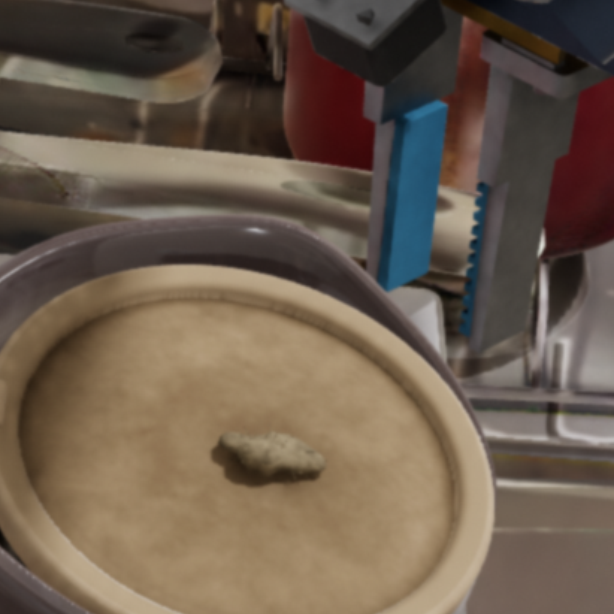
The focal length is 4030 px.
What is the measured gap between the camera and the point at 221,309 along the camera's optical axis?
2.580 ft

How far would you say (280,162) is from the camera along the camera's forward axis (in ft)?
4.244

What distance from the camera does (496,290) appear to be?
3.184 feet

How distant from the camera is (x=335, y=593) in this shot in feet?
2.433

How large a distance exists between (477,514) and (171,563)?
0.207ft

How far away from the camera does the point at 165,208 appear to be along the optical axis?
128.6 centimetres

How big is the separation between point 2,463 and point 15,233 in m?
0.682

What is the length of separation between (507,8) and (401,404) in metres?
0.161

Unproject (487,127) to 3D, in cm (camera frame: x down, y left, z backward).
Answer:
(-4.2, -4.2, -94.2)

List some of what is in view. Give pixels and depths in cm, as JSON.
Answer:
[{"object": "beige round disc", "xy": [398, 477], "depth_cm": 76.5}]

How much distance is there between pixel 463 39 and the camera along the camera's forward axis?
130.0 cm

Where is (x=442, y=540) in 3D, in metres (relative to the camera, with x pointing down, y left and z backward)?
(0.044, -0.026, -0.759)

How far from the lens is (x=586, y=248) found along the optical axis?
136.0cm

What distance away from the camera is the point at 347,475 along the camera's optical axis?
760mm
